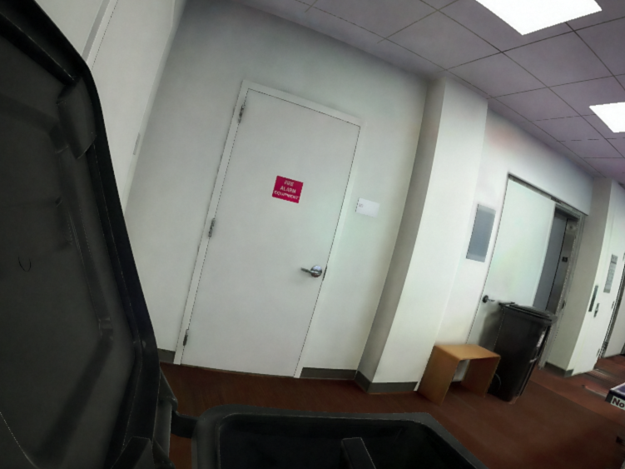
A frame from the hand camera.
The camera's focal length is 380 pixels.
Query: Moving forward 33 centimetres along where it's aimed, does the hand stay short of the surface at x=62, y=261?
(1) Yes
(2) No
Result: (2) No
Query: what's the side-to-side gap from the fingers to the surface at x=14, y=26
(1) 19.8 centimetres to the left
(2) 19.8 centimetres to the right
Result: (1) 19.8 centimetres to the left
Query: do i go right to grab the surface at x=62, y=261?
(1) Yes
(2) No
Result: (2) No
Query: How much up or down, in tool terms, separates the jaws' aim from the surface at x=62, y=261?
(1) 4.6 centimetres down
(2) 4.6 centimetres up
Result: (2) 4.6 centimetres up
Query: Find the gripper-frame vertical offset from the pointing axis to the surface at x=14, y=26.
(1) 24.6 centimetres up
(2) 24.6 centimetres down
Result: (1) 24.6 centimetres up
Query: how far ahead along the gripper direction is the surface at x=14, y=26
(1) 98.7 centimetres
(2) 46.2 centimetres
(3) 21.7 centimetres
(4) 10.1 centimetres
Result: (4) 10.1 centimetres
